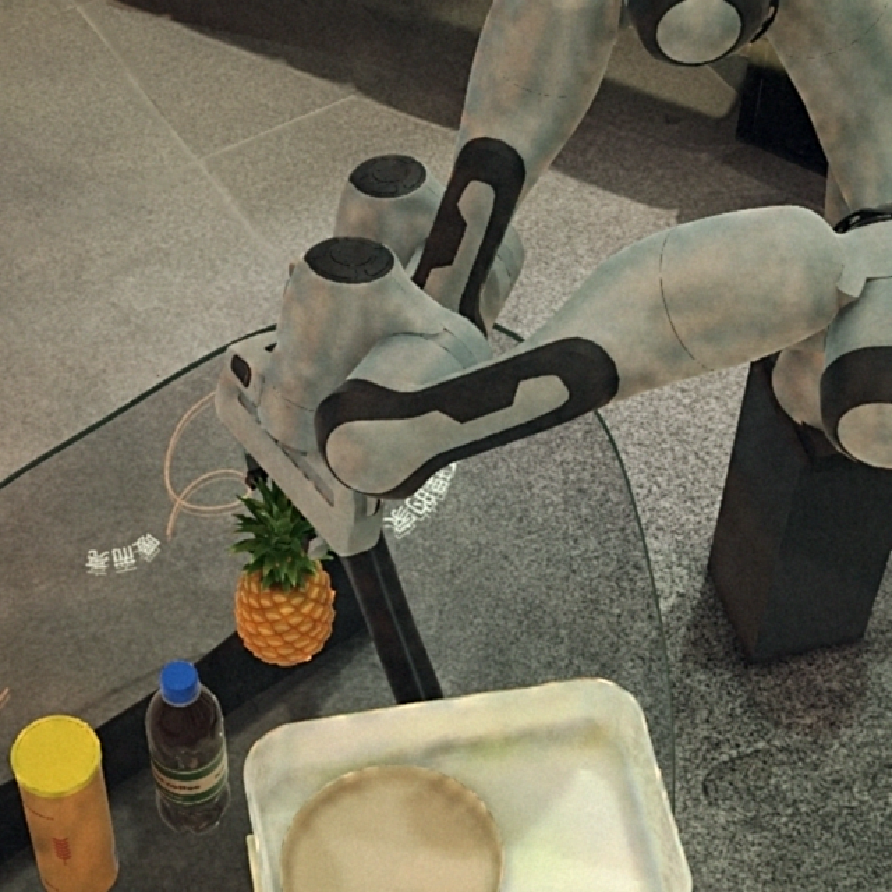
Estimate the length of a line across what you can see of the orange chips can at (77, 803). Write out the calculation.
Physical size: about 6.7 cm
Edge pixels: (25, 812), (107, 799)
Size in pixels = sqrt((107 - 25)^2 + (812 - 799)^2) = 83 px
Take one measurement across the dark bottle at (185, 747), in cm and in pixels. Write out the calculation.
Physical size: about 6.4 cm
Edge pixels: (149, 751), (225, 743)
Size in pixels = sqrt((225 - 149)^2 + (751 - 743)^2) = 76 px
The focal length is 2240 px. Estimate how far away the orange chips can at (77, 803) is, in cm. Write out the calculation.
Depth = focal length * physical size / size in pixels = 2240 * 6.7 / 83 = 180.8 cm
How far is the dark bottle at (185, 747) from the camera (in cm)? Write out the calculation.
Depth = focal length * physical size / size in pixels = 2240 * 6.4 / 76 = 188.6 cm
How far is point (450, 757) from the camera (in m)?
2.027
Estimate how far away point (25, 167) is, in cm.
300.8
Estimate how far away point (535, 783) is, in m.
2.015
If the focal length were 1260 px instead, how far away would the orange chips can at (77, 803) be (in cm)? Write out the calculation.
Depth = focal length * physical size / size in pixels = 1260 * 6.7 / 83 = 101.7 cm
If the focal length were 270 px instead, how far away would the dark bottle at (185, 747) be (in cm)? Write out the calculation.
Depth = focal length * physical size / size in pixels = 270 * 6.4 / 76 = 22.7 cm
